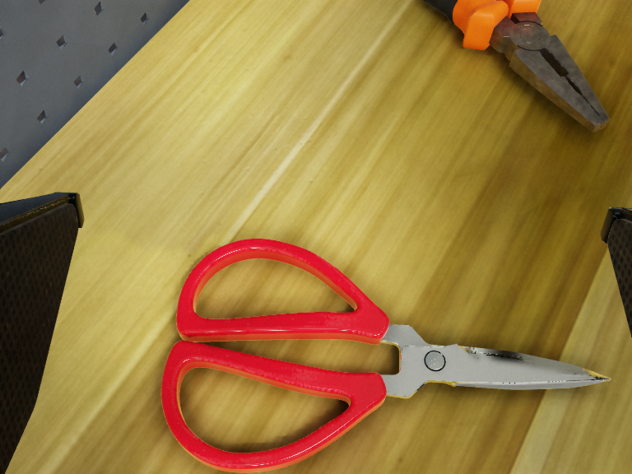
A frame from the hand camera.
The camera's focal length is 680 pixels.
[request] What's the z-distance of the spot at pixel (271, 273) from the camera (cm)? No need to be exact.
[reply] ~27 cm
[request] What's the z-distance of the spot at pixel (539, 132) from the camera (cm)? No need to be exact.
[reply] ~31 cm
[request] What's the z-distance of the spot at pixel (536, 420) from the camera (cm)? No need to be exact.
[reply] ~25 cm
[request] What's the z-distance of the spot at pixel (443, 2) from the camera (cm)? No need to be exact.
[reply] ~33 cm
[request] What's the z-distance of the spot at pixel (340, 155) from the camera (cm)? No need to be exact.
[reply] ~30 cm
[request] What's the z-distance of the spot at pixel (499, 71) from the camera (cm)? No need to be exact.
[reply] ~33 cm
